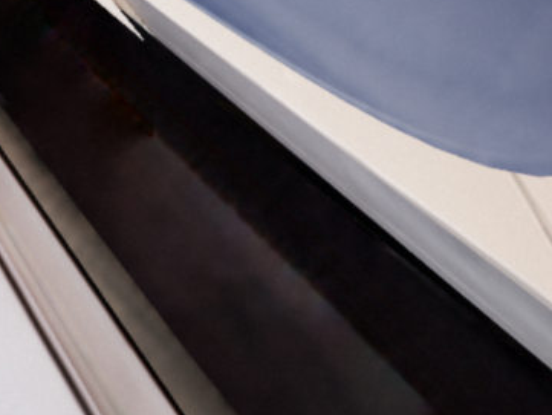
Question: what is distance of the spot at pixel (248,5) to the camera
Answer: around 0.159 m

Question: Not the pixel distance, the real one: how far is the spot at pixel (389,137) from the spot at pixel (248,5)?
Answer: around 0.193 m

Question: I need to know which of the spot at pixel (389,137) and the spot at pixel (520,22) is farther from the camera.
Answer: the spot at pixel (389,137)

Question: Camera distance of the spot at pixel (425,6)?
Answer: around 0.116 m

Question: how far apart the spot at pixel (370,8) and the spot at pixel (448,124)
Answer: around 0.017 m

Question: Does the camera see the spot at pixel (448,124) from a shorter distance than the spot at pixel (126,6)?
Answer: yes

